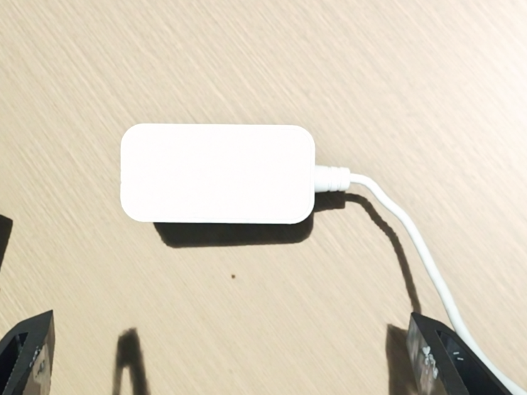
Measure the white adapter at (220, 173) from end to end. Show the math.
True size ≈ 6.6 cm
Endpoints: (120, 172), (350, 175)
Size in pixels = √((350 − 120)² + (175 − 172)²) = 230 px
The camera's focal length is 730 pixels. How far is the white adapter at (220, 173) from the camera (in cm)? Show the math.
Distance from the camera = focal length × true size / size in pixels = 730 × 6.6 / 230 = 20.9 cm
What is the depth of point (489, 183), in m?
0.230
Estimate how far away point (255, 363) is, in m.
0.261
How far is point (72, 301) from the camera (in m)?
0.285
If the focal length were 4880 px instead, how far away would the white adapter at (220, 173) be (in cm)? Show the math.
Distance from the camera = focal length × true size / size in pixels = 4880 × 6.6 / 230 = 140.0 cm
